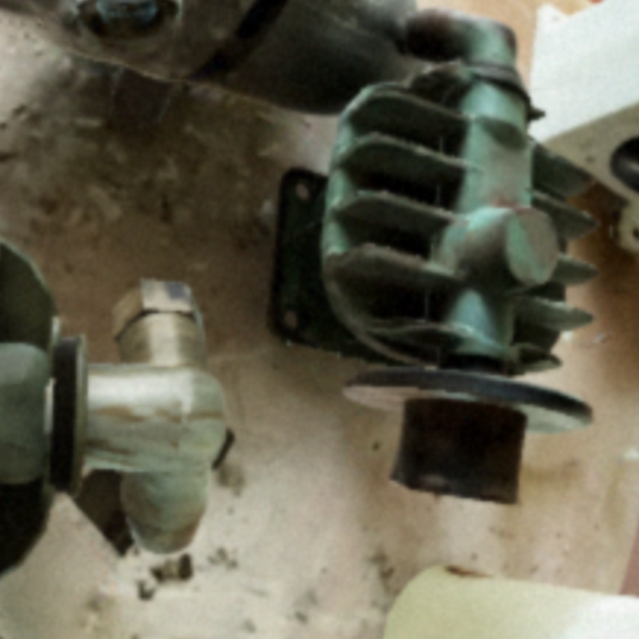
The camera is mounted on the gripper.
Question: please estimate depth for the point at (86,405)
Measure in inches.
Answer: 5.3in, roughly.

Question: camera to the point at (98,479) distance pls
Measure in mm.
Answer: Its depth is about 289mm.

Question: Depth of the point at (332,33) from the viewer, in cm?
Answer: Estimated at 25.5cm.

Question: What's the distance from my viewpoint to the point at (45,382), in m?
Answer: Around 0.137m.

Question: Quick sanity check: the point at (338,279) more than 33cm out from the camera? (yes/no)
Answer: No.

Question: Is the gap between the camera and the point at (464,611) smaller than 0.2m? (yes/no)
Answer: No.

